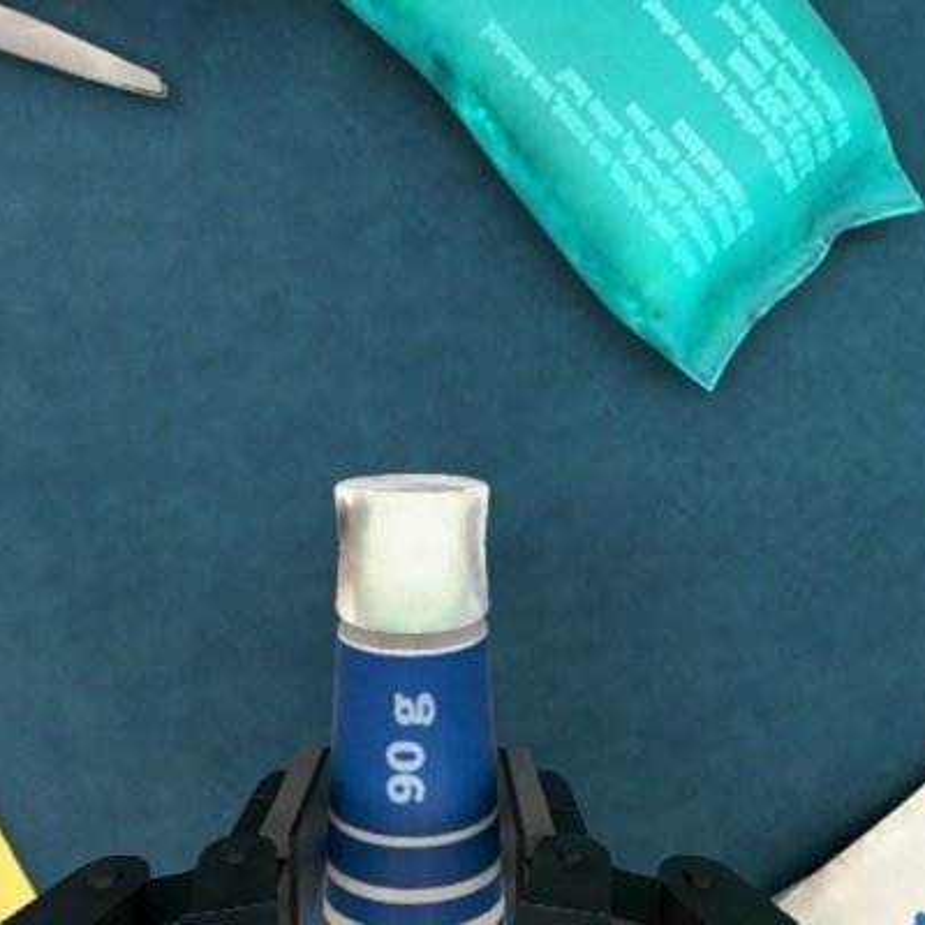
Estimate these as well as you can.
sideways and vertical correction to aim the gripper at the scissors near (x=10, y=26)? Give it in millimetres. It needs 134 mm left and 210 mm up.
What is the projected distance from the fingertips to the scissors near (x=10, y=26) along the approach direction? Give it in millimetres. 90 mm along the approach axis.
